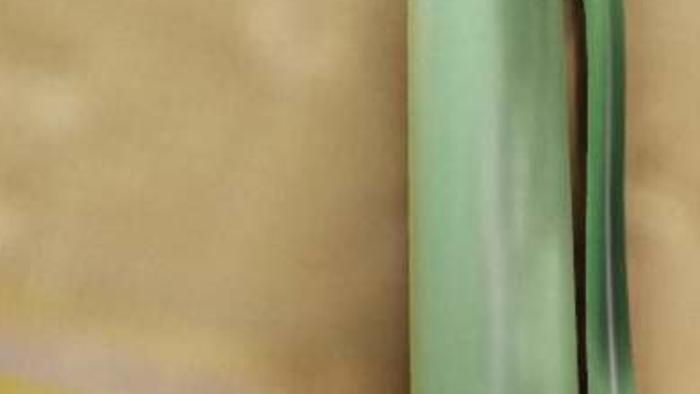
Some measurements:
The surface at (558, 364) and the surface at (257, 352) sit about 2.9 cm from each other.
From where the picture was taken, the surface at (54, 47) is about 14.6 cm away.
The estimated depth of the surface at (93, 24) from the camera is 14.6 cm.
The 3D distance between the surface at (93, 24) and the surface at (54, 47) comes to 0.4 cm.
